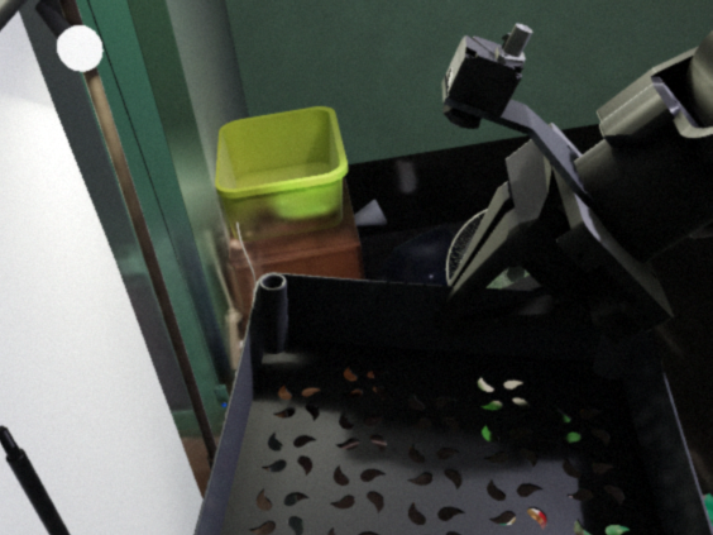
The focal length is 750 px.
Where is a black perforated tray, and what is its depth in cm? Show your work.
Location: (665, 528)
Edge pixels: (219, 439), (684, 439)
Apparent size = 684 - 219 = 465 px
Actual size ≈ 19.8 cm
Distance = focal length · actual size / apparent size = 750 · 19.8 / 465 = 31.9 cm
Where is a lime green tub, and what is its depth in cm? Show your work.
Location: (278, 195)
Edge pixels: (214, 185), (347, 163)
Apparent size = √((347 - 214)² + (185 - 163)²) = 135 px
Actual size ≈ 36.1 cm
Distance = focal length · actual size / apparent size = 750 · 36.1 / 135 = 200.6 cm
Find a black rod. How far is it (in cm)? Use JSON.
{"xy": [25, 474], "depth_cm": 49.9}
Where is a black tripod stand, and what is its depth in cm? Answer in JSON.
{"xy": [187, 372], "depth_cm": 130.5}
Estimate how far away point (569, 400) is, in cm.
38.0
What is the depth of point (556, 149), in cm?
32.8
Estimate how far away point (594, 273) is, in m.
0.353
